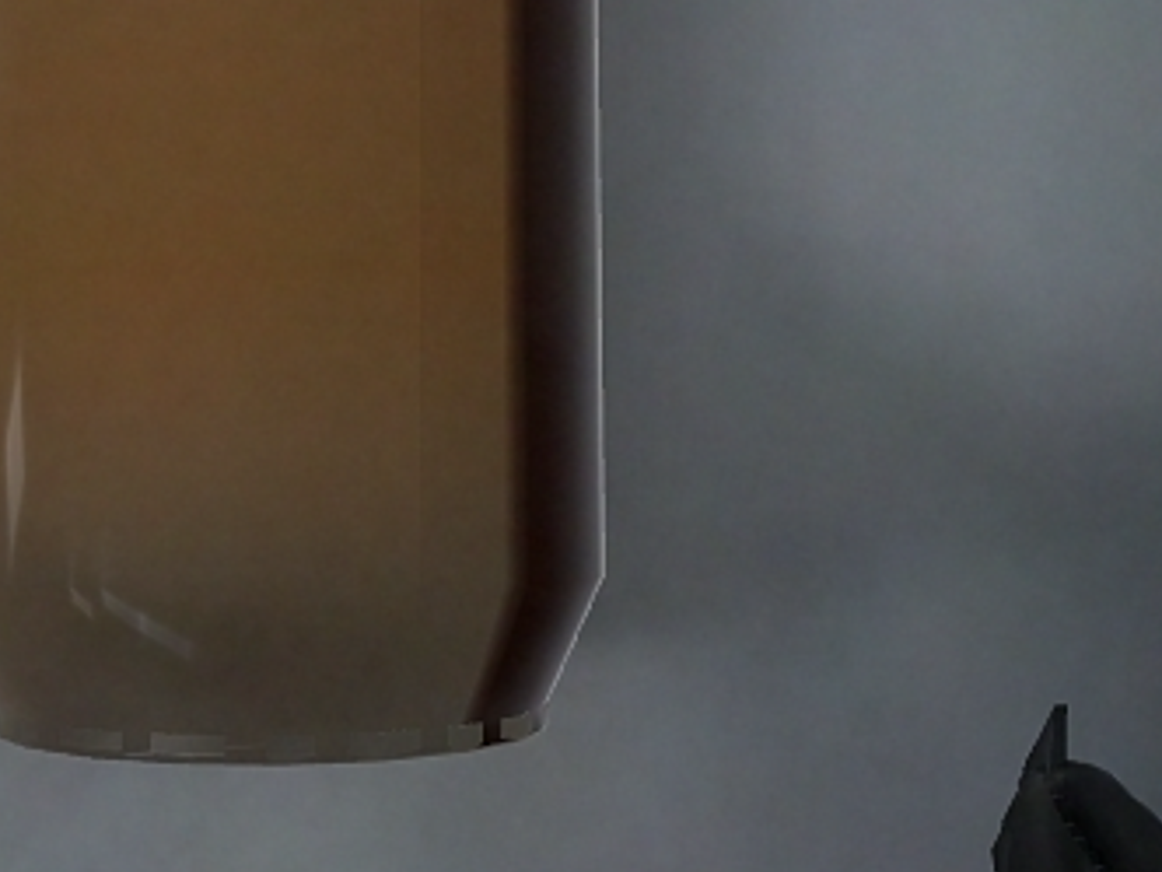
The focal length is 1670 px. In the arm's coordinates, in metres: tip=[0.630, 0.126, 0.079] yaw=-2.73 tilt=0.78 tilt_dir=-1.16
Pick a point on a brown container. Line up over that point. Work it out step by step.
Brown container: at (278, 173)
Going straight down, the gripper lands at: (297, 762)
Error right in the image ≈ -0.001 m
Error up in the image ≈ 0.047 m
Image right, in the arm's axes = (cos(yaw), sin(yaw)) = (cos(-2.73), sin(-2.73)) = (-0.916, -0.400)
Image up, in the arm's axes = (-sin(yaw), cos(yaw)) = (0.400, -0.916)
Move = error right × image right + error up × image up = -0.001 × (-0.916, -0.400) + 0.047 × (0.400, -0.916) = (0.020, -0.043) m
New position = tip + move = (0.630, 0.126) + (0.020, -0.043) = (0.650, 0.083) m
Length of the move = √(0.020² + (-0.043)²) = 0.047 m
Already lined up (within 0.02 m)? 0.047 ≥ 0.02, so no
